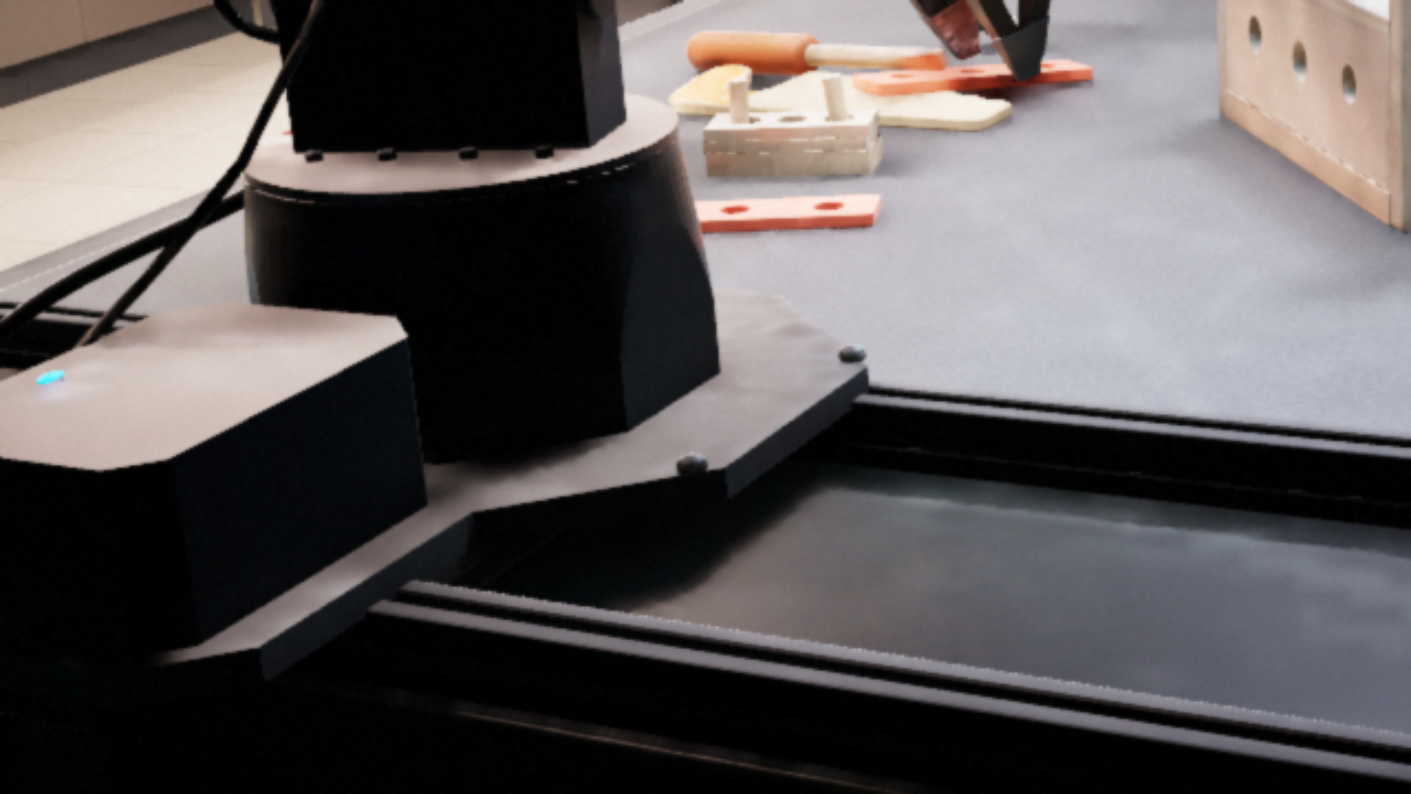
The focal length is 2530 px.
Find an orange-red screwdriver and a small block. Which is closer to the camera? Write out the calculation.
Orange-red screwdriver: at (748, 54), depth ≈ 121.8 cm
Small block: at (863, 157), depth ≈ 103.0 cm
Depths: 103.0 < 121.8
Closer to the camera: small block
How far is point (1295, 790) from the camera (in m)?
0.49
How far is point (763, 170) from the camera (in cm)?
104.2
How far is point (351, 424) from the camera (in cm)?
61.4
